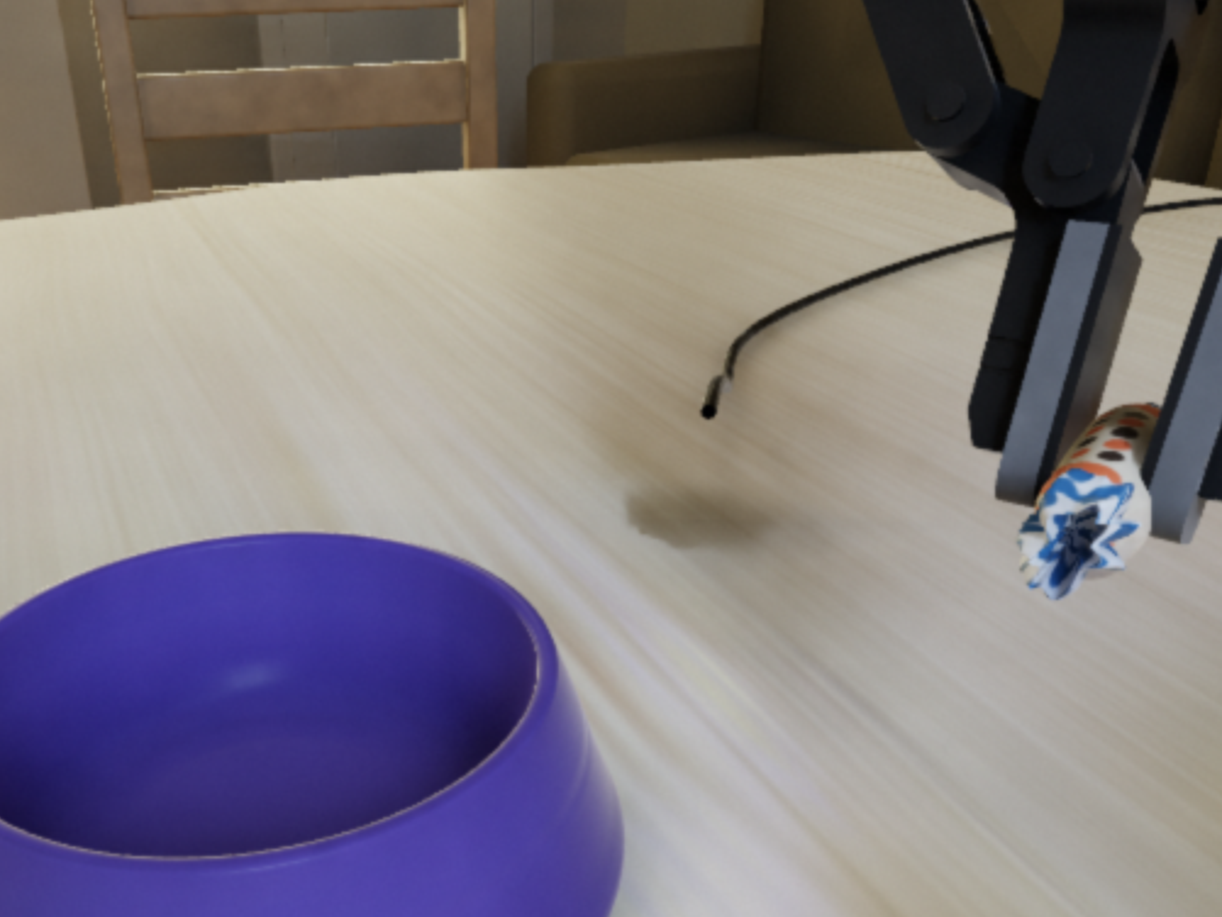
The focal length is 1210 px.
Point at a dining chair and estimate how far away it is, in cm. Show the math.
Pixel: (415, 96)
Endpoints: (100, 64), (494, 55)
Span in the image = √((494 − 100)² + (64 − 55)²) = 394 px
Actual span ≈ 38.9 cm
Depth = focal length × actual span / span in the image = 1210 × 38.9 / 394 = 119.5 cm
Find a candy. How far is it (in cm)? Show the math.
Pixel: (1062, 547)
Endpoints: (1055, 471), (1148, 533)
Span in the image = √((1148 − 1055)² + (533 − 471)²) = 112 px
Actual span ≈ 1.4 cm
Depth = focal length × actual span / span in the image = 1210 × 1.4 / 112 = 15.1 cm
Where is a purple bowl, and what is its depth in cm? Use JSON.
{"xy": [396, 796], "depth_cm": 21.4}
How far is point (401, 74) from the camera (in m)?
1.233
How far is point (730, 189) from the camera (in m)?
0.745
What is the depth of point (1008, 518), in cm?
31.9
